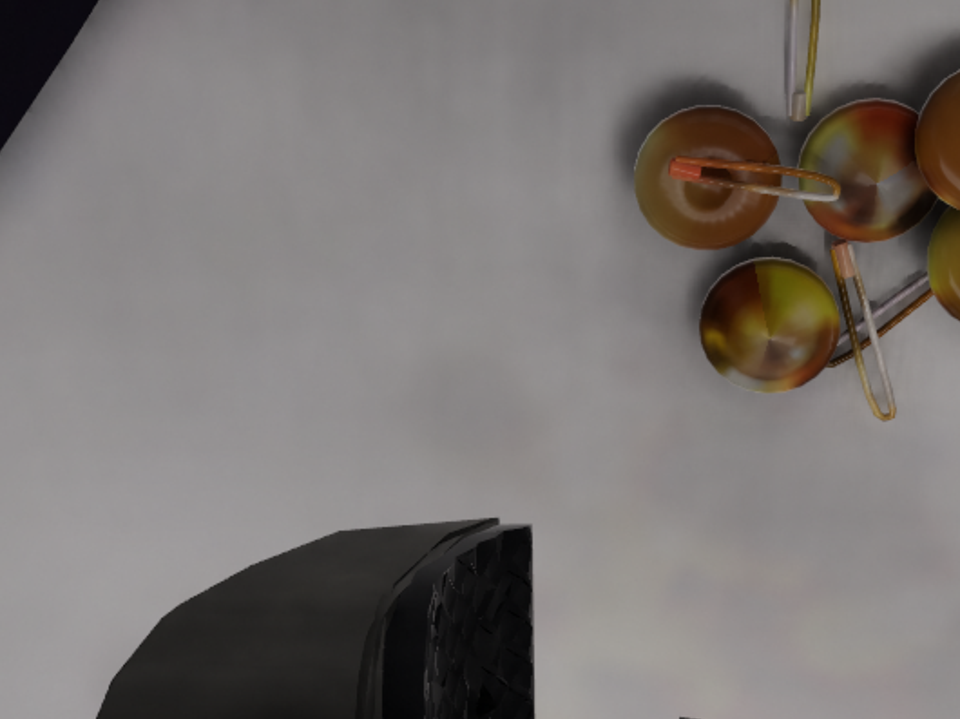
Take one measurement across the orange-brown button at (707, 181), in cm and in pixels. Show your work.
Actual size ~ 1.9 cm
Opposite edges: (707, 105), (707, 249)
Size in pixels = 249 - 105 = 144 px
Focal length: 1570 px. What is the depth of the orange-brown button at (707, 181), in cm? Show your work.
Distance = focal length * actual size / size in pixels = 1570 * 1.9 / 144 = 20.7 cm
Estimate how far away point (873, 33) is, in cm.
20.6
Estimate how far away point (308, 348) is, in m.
0.226
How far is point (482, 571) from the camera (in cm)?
10.8
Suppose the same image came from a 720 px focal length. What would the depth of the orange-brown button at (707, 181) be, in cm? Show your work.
Distance = focal length * actual size / size in pixels = 720 * 1.9 / 144 = 9.5 cm
